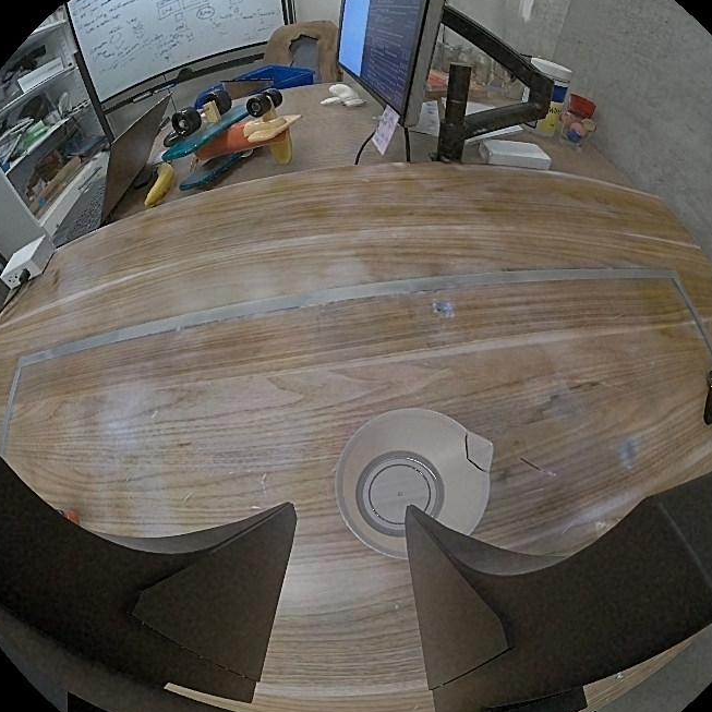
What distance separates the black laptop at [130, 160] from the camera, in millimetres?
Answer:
From the viewpoint of this photo, the black laptop at [130, 160] is 491 mm away.
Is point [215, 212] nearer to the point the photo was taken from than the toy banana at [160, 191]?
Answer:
yes
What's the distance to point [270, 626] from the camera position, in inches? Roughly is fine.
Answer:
The distance between the lens and point [270, 626] is 3 in.
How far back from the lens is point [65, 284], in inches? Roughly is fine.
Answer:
From the lens, point [65, 284] is about 15 in away.
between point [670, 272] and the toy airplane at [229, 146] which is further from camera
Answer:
Depth comparison of point [670, 272] and the toy airplane at [229, 146]: the farther is the toy airplane at [229, 146].
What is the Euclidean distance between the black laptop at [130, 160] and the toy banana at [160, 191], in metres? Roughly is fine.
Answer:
The distance of the black laptop at [130, 160] from the toy banana at [160, 191] is about 0.14 m.
